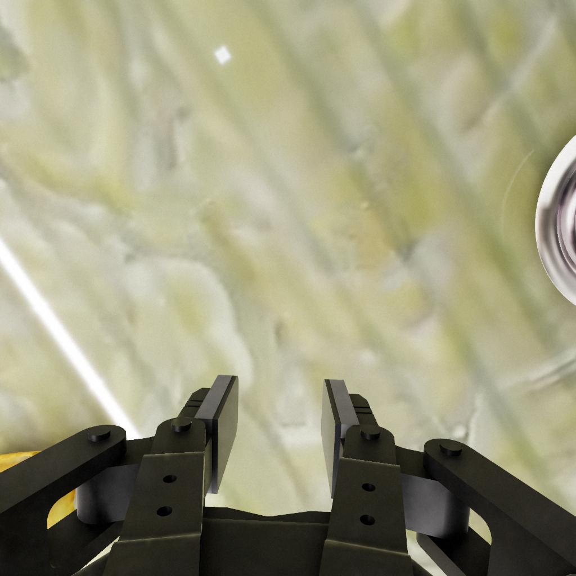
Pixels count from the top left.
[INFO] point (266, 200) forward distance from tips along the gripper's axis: 9.4 cm.
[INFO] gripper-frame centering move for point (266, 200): Left by 1.0 cm / up by 7.5 cm.
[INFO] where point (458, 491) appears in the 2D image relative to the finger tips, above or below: Below.
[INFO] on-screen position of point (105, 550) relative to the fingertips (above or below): Below.
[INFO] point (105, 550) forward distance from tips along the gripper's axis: 10.0 cm.
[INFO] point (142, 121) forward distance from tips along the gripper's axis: 9.6 cm.
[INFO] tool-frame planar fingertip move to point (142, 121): Left by 7.5 cm / up by 11.6 cm.
